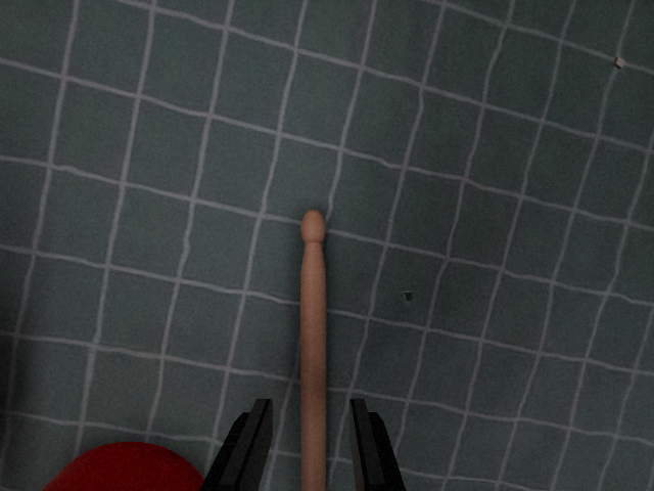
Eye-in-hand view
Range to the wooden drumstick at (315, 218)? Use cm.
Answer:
12 cm
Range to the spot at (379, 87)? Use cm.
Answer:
13 cm
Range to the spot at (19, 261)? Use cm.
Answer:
12 cm
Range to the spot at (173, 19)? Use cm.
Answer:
12 cm
